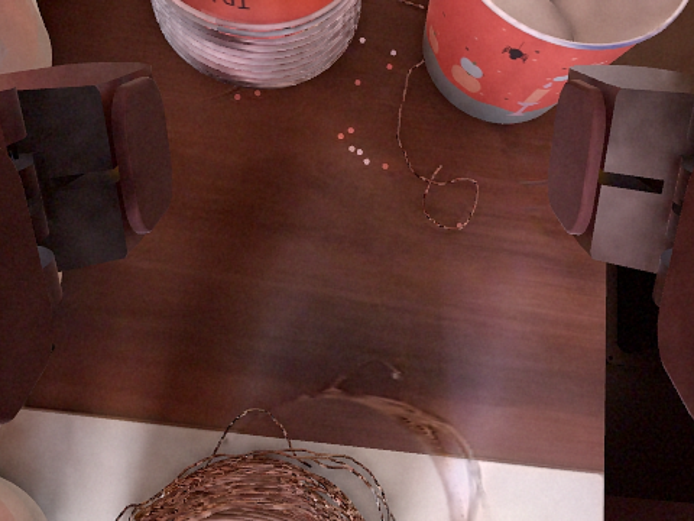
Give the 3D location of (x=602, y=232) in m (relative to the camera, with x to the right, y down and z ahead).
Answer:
(0.049, -0.005, 0.112)

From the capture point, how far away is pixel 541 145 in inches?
18.76

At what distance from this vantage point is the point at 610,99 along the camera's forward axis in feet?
0.347

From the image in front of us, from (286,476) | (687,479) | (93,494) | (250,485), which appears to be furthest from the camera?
(687,479)

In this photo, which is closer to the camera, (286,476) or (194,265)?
(286,476)

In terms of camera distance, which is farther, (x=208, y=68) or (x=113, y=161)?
(x=208, y=68)

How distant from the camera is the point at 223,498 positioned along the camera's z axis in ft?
0.850

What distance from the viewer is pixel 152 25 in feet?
1.523

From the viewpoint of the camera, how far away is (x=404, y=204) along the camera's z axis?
0.453 m

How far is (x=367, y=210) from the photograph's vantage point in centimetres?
44.8

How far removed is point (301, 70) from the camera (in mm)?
453

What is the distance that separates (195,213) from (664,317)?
0.390 meters

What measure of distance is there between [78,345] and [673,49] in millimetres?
769

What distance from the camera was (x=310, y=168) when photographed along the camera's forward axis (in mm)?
451

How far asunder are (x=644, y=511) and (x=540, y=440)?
0.776 metres

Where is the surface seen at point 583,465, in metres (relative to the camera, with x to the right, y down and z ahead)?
(0.172, 0.149, 0.422)

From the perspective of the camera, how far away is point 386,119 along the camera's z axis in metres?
0.467

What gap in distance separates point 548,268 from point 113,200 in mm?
395

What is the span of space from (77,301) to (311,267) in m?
0.162

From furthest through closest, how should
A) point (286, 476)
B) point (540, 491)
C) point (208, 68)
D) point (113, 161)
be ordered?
point (208, 68) > point (540, 491) > point (286, 476) > point (113, 161)

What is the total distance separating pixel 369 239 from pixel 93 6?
0.914 ft

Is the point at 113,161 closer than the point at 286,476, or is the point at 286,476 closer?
the point at 113,161

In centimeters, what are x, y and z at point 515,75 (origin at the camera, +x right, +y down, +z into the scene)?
(11.4, -12.5, 39.5)
